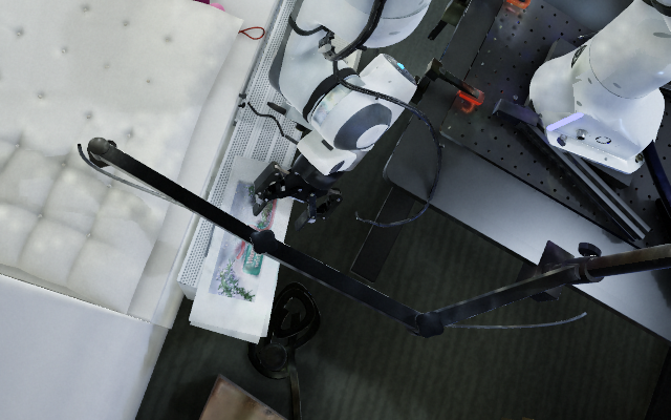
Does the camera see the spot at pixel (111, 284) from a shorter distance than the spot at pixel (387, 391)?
yes
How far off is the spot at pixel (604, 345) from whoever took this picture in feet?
5.9
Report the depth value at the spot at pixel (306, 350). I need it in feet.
5.3
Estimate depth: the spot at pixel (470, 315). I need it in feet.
2.7
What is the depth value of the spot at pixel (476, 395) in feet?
5.5
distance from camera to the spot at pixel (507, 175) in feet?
3.3
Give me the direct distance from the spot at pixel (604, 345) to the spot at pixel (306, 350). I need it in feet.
2.8
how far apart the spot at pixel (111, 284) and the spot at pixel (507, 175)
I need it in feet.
2.0
